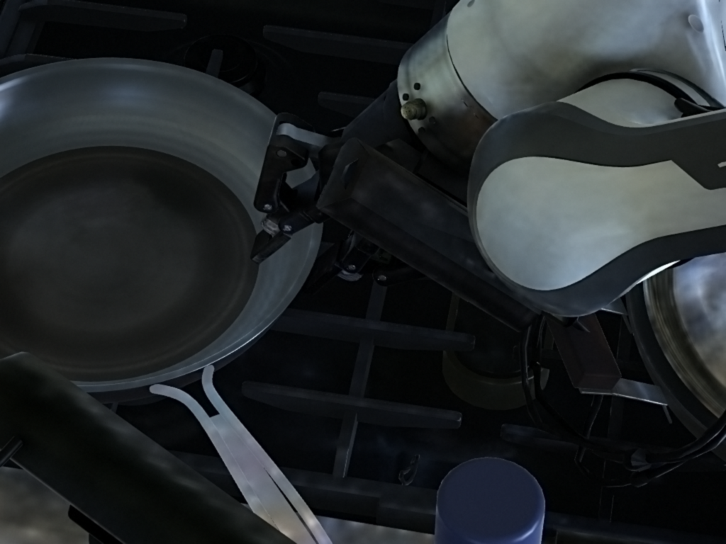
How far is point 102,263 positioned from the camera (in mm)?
1310

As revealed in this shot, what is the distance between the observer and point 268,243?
1.257 m

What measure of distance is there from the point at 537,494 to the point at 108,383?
30.64 inches

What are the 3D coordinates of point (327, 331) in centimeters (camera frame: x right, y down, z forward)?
(-2.1, 3.6, 129.4)

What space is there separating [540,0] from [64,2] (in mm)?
512

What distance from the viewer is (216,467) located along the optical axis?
1230 millimetres

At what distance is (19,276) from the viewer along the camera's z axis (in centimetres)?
130.2

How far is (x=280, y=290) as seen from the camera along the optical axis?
128.9cm

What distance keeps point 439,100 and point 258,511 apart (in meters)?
0.230

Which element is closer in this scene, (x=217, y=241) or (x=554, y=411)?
(x=554, y=411)

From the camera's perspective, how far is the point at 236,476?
111.6cm

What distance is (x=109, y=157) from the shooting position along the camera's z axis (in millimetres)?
1369

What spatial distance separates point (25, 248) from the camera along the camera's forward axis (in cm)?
131.7

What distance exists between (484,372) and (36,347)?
0.268 m

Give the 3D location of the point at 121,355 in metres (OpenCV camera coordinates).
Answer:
(-0.141, 0.049, 1.264)

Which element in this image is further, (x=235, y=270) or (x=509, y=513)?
(x=235, y=270)

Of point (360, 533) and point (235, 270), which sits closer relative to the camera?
point (360, 533)
